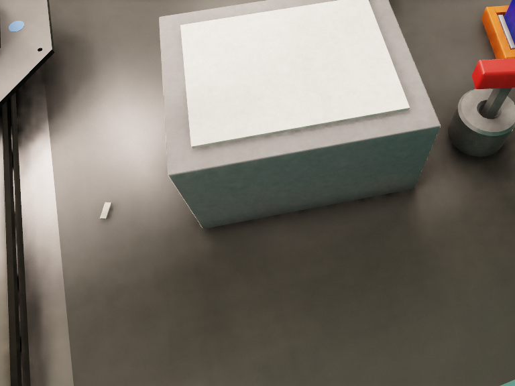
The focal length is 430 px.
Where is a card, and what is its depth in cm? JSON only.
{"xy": [260, 55], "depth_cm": 27.5}
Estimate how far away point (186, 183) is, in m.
0.250
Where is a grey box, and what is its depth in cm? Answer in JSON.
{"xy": [233, 192], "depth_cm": 27.1}
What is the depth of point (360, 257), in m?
0.299
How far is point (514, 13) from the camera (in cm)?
36.5
